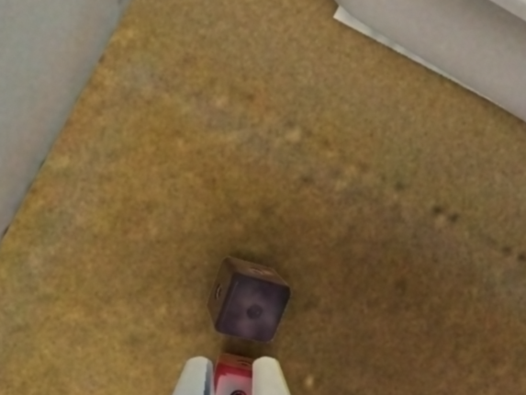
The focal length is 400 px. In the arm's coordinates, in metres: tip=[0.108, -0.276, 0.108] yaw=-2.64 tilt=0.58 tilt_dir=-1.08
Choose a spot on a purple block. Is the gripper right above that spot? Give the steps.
Purple block: at (249, 300)
Going straight down, the gripper lands at: (237, 304)
Error right in the picture ≈ 0.006 m
Error up in the picture ≈ 0.002 m
Picture right, in the arm's axes = (cos(yaw), sin(yaw)) = (cos(-2.64), sin(-2.64)) = (-0.877, -0.481)
Picture up, in the arm's axes = (-sin(yaw), cos(yaw)) = (0.481, -0.877)
Move = error right × picture right + error up × picture up = 0.006 × (-0.877, -0.481) + 0.002 × (0.481, -0.877) = (-0.004, -0.005) m
Goal = tip + move = (0.108, -0.276) + (-0.004, -0.005) = (0.104, -0.281) m
Length of the move = √((-0.004)² + (-0.005)²) = 0.006 m
Lined up (within 0.02 m)? 0.006 < 0.02, so yes
